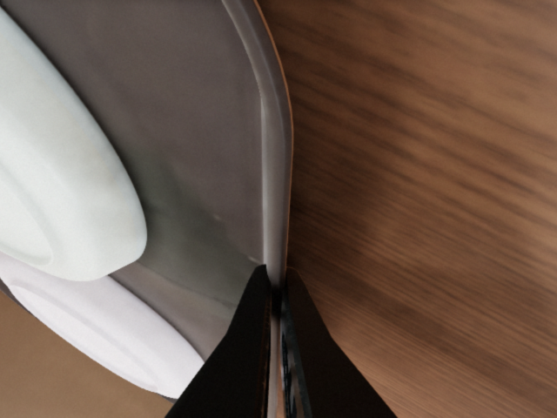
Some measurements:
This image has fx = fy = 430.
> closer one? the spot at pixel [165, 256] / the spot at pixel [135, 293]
The spot at pixel [165, 256]
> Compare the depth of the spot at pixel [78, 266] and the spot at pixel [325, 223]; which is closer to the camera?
The spot at pixel [325, 223]
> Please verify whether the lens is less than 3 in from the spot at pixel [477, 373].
Nope
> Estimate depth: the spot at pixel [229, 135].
~4.2 in
